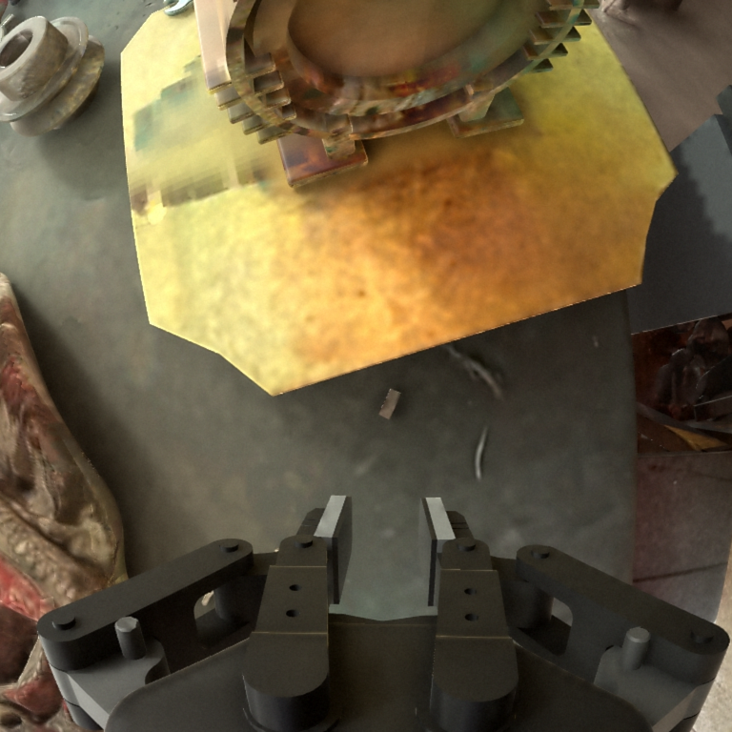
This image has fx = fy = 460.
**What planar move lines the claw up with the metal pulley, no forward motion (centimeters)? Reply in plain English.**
The end effector points straight at the metal pulley after shifting 20.9 cm to the left and 24.1 cm up.

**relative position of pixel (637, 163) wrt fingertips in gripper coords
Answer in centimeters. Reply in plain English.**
Using the gripper's own axes, the move from the fingertips to pixel (637, 163) is 11.9 cm to the right, 14.9 cm up and 4.5 cm forward.

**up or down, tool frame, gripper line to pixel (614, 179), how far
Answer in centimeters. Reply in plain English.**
Looking through the wrist camera, the vertical separation between the gripper's forward line and pixel (614, 179) is 13.8 cm up.

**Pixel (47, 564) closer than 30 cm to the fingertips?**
yes

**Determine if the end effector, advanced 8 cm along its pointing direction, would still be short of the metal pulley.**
no

